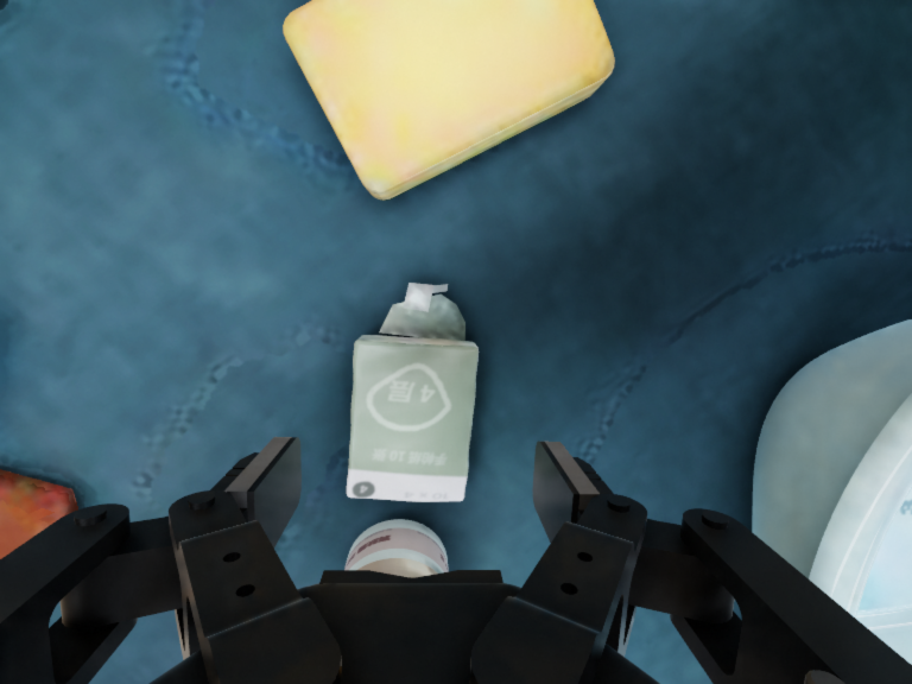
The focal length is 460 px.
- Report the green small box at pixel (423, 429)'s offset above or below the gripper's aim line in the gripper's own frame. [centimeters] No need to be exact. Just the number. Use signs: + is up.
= -1
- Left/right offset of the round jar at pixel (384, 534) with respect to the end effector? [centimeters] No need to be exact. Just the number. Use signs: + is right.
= -2
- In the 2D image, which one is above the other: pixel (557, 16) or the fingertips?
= pixel (557, 16)
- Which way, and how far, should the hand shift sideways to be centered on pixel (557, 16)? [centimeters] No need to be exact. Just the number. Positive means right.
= 5
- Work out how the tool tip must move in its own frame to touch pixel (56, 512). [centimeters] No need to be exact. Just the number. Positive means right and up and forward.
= -17, -5, 7
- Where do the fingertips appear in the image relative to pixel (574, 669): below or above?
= above
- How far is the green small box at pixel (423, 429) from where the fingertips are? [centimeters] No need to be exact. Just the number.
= 6
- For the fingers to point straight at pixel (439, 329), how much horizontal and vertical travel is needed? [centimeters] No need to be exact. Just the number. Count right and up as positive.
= 1, 3
